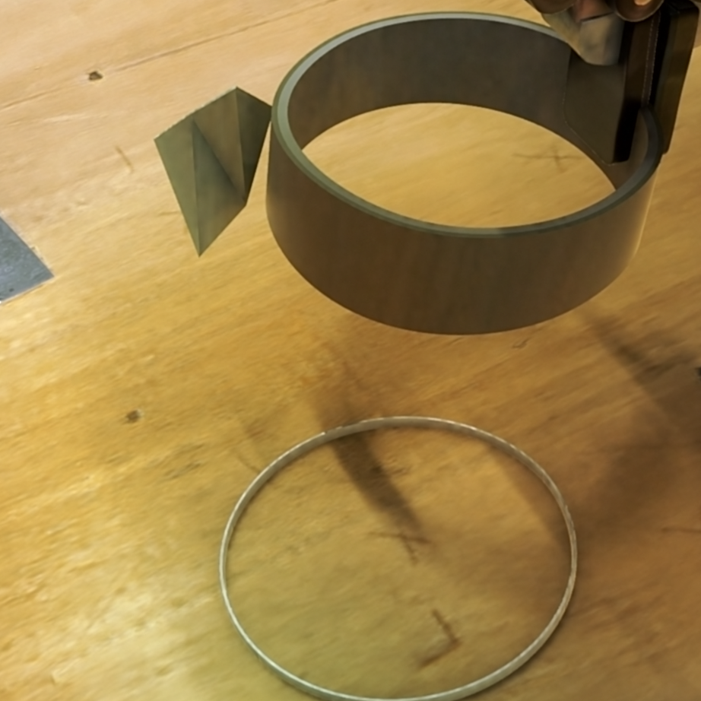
Prompt: depth from camera for pixel <228, 456>
(in cm) Tell me briefly.
Response: Approximately 31.7 cm.

Prompt: Range to the thin ring at <452, 424>? (in cm) Answer in a sentence.
Response: It's 31.4 cm away.

Prompt: what is distance between pixel <37, 55> and the thin ring at <452, 424>
(in cm) Answer in a sentence.
Response: It's about 23.9 cm.

